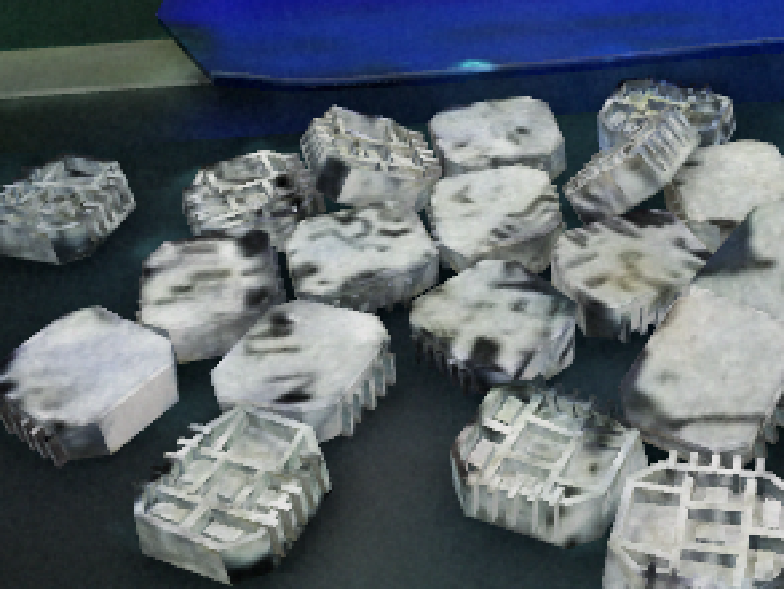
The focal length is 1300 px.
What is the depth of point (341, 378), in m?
0.375
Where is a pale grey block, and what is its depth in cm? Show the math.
Pixel: (218, 520)
Edges: (176, 564), (281, 418)
Span in pixels = √((281 - 176)² + (564 - 418)²) = 180 px
Actual span ≈ 4.7 cm
Depth = focal length · actual span / span in pixels = 1300 · 4.7 / 180 = 33.9 cm
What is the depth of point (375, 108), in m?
0.515
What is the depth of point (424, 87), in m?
0.511
